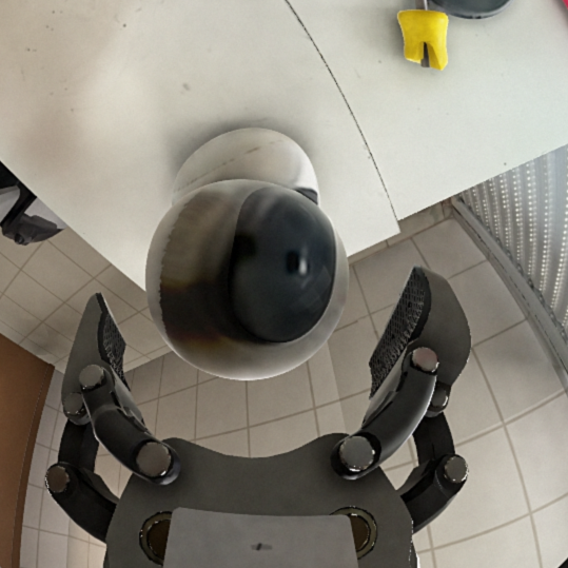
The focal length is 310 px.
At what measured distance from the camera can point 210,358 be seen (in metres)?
0.09

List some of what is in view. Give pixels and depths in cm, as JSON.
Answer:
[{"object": "yellow handled screwdriver", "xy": [420, 28], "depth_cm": 10.0}]

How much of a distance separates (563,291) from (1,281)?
2498 millimetres

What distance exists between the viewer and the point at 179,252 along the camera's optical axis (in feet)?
0.29

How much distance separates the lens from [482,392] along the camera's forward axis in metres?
0.89

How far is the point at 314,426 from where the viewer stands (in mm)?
1152

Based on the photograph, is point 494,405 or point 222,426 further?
point 222,426

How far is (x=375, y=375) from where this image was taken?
0.13 m

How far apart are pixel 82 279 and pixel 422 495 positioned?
1715 millimetres

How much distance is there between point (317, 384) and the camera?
4.144 ft

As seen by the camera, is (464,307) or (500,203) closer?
(500,203)

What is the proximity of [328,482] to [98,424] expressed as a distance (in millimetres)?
54

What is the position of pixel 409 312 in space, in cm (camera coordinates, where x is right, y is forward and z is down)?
(4.2, 10.0, 0.9)

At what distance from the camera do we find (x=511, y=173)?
0.67 metres

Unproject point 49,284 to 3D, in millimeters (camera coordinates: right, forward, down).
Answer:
(-1275, 1378, -9)

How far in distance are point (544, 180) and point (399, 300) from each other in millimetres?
749

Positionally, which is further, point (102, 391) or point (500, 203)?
point (500, 203)

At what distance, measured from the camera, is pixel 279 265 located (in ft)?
0.28
